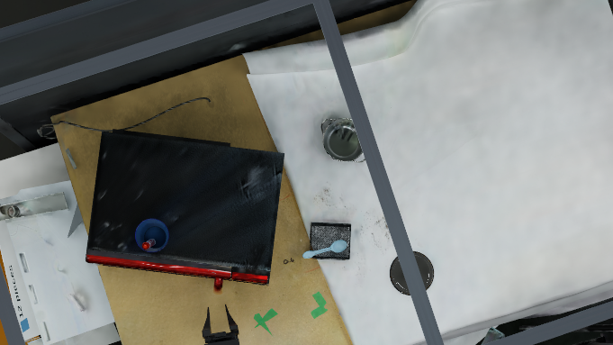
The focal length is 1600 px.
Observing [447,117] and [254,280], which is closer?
[254,280]

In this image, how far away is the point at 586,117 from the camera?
177.80 inches

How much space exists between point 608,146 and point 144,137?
4.312 ft

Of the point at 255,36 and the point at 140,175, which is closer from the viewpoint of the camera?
the point at 140,175

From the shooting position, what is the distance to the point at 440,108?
4.50m

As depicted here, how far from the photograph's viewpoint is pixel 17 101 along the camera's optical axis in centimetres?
425.9

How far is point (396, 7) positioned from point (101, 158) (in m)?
0.97

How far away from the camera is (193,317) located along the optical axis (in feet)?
14.51

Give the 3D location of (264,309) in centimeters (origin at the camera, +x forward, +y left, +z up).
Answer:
(443.2, 11.7, -37.8)

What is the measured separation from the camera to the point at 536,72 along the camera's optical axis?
178.09 inches

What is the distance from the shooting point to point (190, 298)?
14.526ft

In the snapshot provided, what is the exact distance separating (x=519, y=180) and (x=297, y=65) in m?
0.70

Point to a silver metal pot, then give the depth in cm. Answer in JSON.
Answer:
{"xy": [335, 139], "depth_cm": 448.1}

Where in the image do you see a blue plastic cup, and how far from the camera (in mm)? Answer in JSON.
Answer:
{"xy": [152, 227], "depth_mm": 4152}

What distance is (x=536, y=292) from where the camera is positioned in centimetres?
446.3

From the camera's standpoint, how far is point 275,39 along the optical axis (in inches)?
180.13

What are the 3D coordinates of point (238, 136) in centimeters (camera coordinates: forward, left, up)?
(447.6, 18.8, 10.0)

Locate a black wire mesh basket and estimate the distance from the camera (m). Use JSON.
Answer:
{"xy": [338, 258], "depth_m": 4.388}

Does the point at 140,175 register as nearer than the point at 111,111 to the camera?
Yes

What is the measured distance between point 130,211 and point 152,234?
85mm
